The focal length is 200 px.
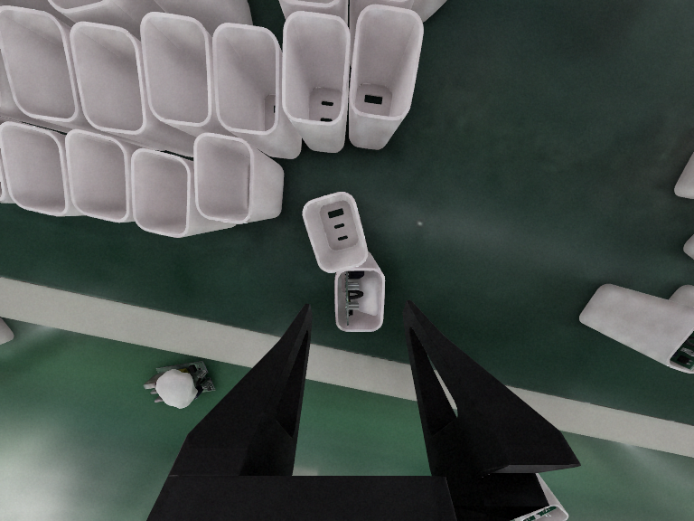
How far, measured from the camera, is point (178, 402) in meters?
0.19

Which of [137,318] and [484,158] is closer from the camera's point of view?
[484,158]

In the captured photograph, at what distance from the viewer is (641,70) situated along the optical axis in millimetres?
138

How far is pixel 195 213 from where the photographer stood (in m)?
0.11

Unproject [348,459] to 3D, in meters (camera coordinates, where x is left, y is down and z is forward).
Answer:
(-0.002, 0.238, 0.240)

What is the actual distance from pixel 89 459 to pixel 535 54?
0.58 meters

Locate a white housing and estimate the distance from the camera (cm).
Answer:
(349,256), 13.8 cm

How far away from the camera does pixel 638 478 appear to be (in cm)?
25.0

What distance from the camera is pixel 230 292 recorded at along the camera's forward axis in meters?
0.18

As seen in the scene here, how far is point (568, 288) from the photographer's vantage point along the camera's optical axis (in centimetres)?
17.9

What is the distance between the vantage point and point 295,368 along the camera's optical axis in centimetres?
10.9

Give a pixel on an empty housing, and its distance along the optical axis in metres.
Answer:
(192,66), 0.114 metres

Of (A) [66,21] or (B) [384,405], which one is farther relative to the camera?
(B) [384,405]

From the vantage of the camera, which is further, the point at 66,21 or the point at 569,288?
the point at 569,288

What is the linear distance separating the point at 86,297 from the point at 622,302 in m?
0.45

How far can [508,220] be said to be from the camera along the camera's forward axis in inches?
6.43

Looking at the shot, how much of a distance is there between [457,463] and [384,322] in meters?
0.12

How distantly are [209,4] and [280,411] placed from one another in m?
0.19

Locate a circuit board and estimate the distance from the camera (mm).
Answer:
(357,296), 128 mm

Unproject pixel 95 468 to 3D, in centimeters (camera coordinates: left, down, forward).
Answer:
(30.4, 25.1, 24.2)
